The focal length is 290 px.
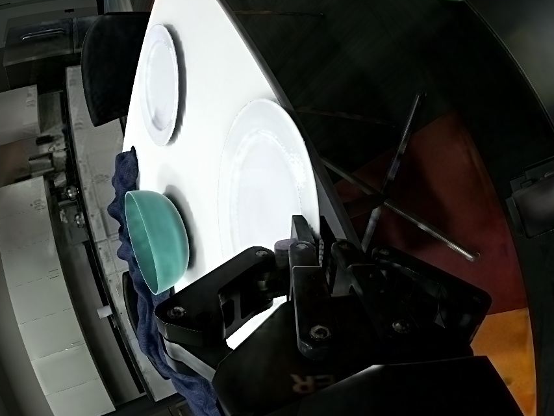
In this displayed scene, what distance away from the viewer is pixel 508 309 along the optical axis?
0.651 meters

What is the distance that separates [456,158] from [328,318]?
33.13 inches

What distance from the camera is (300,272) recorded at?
0.338 feet

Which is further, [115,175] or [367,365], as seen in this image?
[115,175]

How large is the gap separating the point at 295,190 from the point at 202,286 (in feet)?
0.338

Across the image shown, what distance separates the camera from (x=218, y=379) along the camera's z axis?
0.068 metres

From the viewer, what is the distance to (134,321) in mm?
1038

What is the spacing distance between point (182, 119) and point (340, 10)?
870 mm

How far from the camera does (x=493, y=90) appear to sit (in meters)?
0.595

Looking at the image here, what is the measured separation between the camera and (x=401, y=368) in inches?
1.62

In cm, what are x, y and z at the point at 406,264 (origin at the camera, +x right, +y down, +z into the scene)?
(5.6, 2.3, 11.7)

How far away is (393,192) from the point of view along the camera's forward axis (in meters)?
0.927

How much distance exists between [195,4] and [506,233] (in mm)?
868

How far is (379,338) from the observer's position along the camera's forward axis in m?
0.079

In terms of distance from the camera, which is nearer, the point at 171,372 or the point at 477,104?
the point at 171,372

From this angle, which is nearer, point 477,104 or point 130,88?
point 477,104

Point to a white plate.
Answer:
(152,99)

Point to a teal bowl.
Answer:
(162,249)

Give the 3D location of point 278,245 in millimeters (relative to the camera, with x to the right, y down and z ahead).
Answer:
(1, 18, 142)
